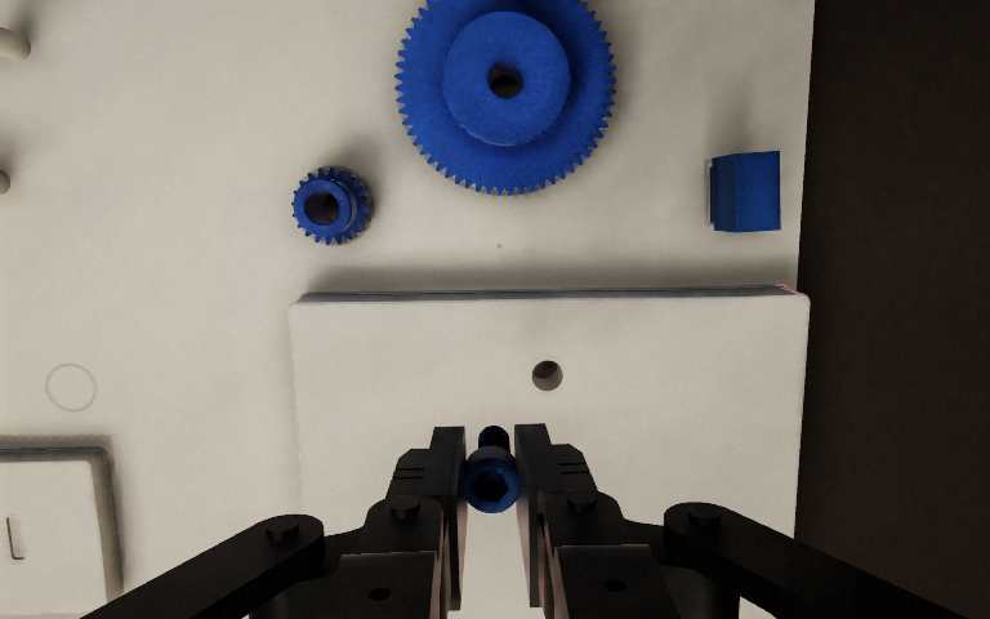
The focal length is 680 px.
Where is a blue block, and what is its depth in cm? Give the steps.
Location: (736, 200)
Endpoints: (744, 153), (746, 231)
Span in the image = sqrt((746 - 744)^2 + (231 - 153)^2) = 78 px
Physical span ≈ 2.1 cm
Depth = focal length * physical span / span in the image = 680 * 2.1 / 78 = 18.3 cm
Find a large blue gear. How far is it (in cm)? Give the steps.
Location: (463, 76)
Endpoints: (397, 98), (608, 98)
Span in the image = 608 - 397 = 211 px
Physical span ≈ 5.9 cm
Depth = focal length * physical span / span in the image = 680 * 5.9 / 211 = 19.0 cm
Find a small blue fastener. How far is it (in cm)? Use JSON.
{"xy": [491, 495], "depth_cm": 14.8}
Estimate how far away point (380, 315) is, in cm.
19.7
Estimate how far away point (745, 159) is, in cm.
17.9
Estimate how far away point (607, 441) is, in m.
0.204
